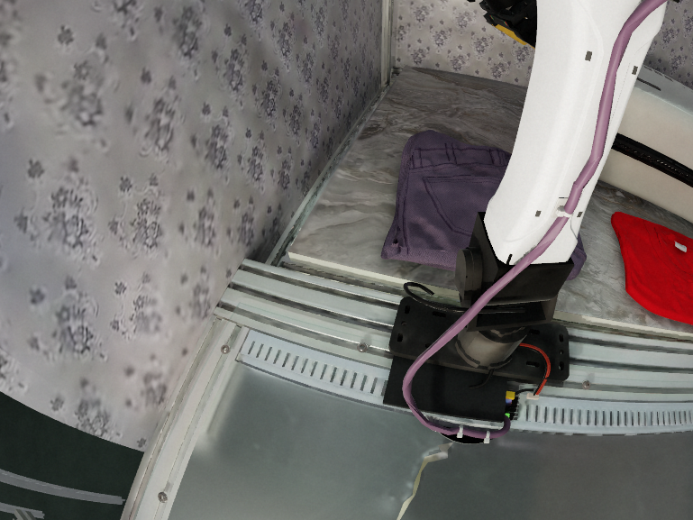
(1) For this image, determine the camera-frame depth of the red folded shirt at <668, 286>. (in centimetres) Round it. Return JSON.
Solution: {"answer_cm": 33}
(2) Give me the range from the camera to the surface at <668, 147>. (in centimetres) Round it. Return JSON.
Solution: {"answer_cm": 35}
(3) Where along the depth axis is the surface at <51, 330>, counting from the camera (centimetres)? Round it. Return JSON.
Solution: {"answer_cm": 18}
